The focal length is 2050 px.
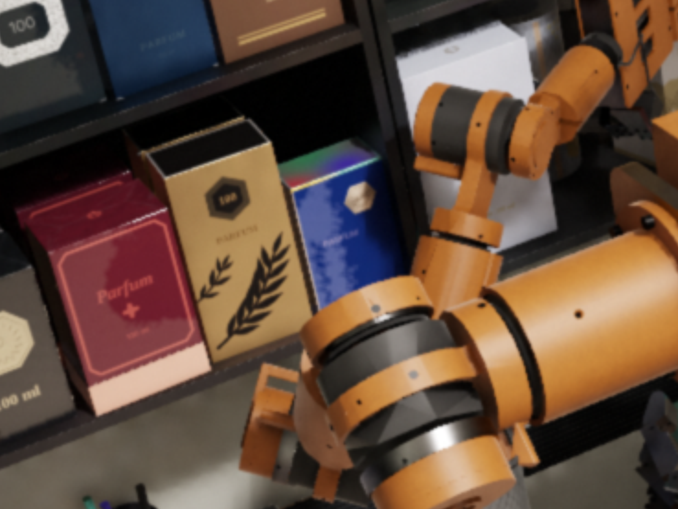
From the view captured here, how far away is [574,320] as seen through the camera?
1382 mm

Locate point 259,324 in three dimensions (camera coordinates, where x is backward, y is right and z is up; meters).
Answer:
(-1.881, -0.072, -0.064)

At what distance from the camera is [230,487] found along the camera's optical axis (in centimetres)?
223.6

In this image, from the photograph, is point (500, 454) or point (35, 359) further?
point (35, 359)

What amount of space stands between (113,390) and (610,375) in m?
0.59

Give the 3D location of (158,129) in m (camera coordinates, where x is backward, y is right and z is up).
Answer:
(-1.882, -0.165, 0.115)

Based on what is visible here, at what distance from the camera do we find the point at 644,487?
7.010 feet

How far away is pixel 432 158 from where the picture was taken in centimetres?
174.7

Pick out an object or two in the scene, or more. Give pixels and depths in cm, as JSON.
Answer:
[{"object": "dark red box", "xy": [175, 364], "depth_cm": 185.2}]

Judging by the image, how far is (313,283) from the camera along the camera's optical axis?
6.190 ft

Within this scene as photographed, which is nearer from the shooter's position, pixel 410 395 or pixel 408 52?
pixel 410 395

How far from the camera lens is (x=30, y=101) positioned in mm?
1734

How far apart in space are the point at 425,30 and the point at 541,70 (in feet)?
0.45

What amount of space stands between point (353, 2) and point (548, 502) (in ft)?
2.10

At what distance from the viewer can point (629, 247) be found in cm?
141.9

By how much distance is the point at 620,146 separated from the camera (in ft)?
6.83

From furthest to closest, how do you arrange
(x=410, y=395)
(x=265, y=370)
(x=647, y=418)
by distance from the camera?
(x=647, y=418) → (x=265, y=370) → (x=410, y=395)

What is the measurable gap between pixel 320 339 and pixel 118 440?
81.6cm
